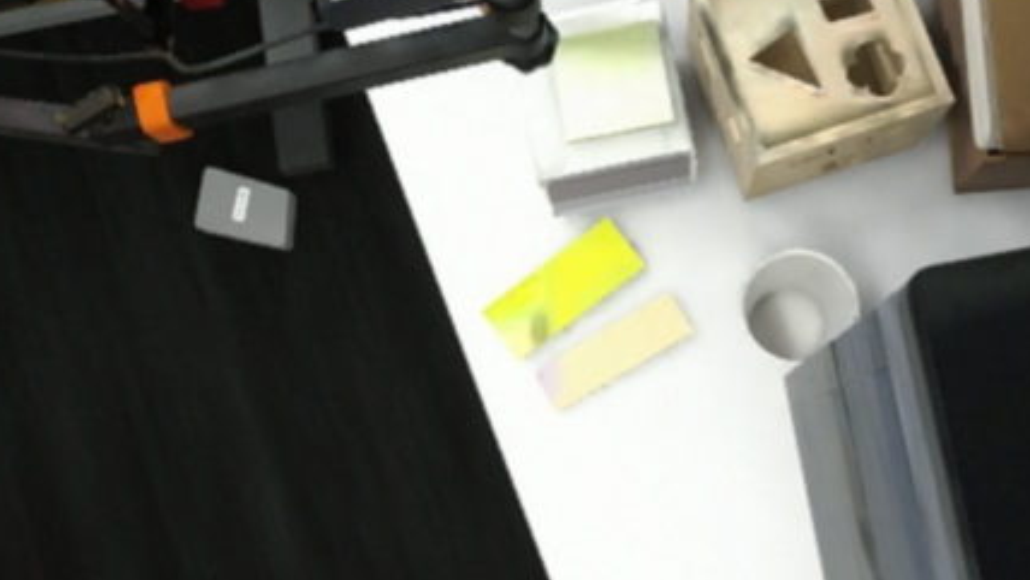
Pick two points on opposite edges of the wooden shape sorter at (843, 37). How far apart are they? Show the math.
Actual size ≈ 12.1 cm
Edges: (736, 74), (902, 17)
Apparent size = √((902 − 736)² + (74 − 17)²) = 176 px
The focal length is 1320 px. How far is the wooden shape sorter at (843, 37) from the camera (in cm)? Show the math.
Distance from the camera = focal length × actual size ÷ apparent size = 1320 × 12.1 ÷ 176 = 90.8 cm
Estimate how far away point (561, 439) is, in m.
1.068
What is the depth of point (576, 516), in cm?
105.8
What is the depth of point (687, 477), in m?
1.049
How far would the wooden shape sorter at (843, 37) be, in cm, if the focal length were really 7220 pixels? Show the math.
Distance from the camera = focal length × actual size ÷ apparent size = 7220 × 12.1 ÷ 176 = 496.4 cm
